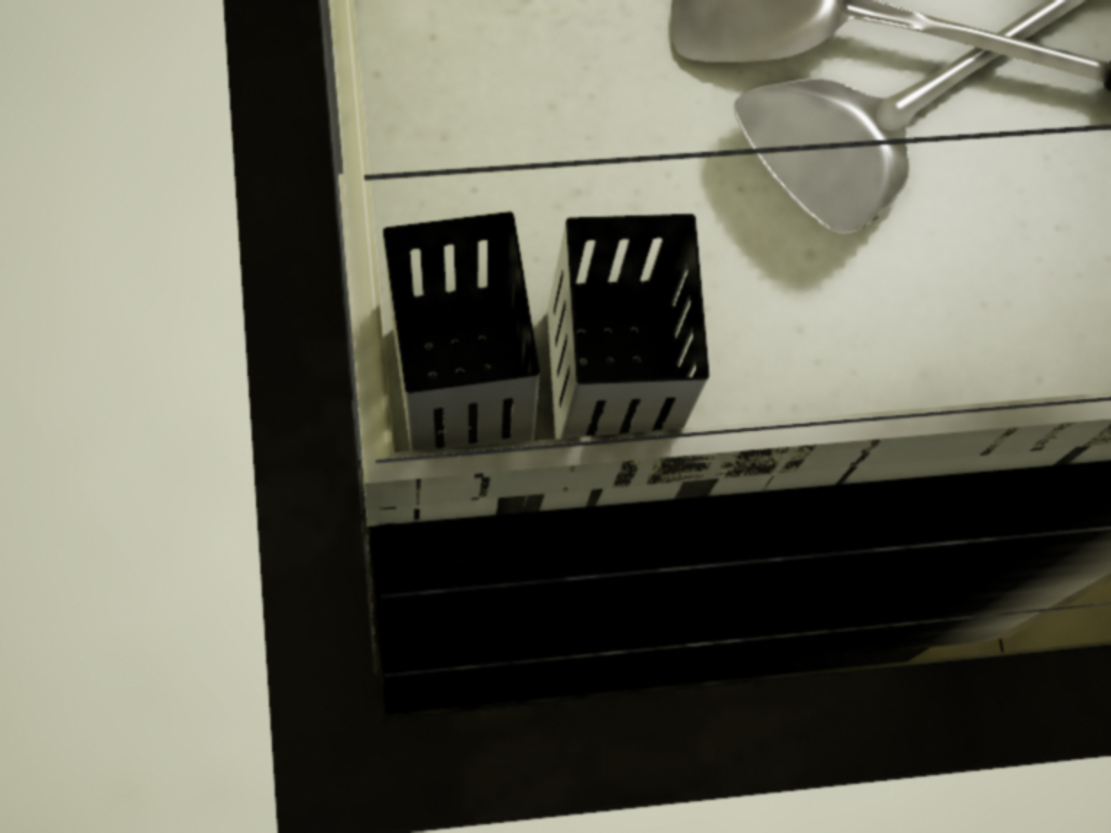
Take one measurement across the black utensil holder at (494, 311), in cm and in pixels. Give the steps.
Physical span: about 6.2 cm
Edges: (395, 342), (532, 324)
Apparent span = sqrt((532 - 395)^2 + (342 - 324)^2) = 138 px
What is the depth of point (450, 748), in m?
1.621
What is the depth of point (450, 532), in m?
0.967
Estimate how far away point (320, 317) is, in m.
1.737
